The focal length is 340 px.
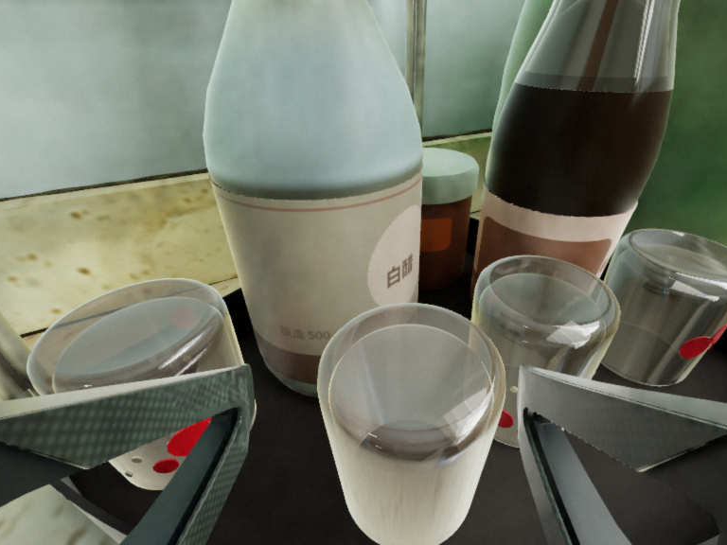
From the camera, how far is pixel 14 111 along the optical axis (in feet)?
0.680

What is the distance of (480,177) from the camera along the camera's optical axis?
1.142ft

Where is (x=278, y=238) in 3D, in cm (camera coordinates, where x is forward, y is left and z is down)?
(12.2, 2.7, -1.2)

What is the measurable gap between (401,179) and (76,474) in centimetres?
17.3

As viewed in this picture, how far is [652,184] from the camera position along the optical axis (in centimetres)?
16.4

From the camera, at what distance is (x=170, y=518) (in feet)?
0.235

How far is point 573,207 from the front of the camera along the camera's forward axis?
120 millimetres

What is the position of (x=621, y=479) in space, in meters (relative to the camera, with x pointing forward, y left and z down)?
(0.125, -0.104, 0.082)

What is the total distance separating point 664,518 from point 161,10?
338 millimetres

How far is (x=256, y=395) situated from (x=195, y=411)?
11.0 cm

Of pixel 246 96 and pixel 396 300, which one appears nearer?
pixel 246 96

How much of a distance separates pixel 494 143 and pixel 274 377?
154 millimetres

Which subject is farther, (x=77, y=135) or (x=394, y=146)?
(x=77, y=135)

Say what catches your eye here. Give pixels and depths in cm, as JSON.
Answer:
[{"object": "small glass", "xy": [392, 422], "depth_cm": 8.2}]

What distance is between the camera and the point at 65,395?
58 millimetres

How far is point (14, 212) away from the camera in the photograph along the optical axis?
0.215m

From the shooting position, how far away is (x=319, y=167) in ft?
0.354

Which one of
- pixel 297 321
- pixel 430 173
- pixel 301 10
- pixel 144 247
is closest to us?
pixel 301 10
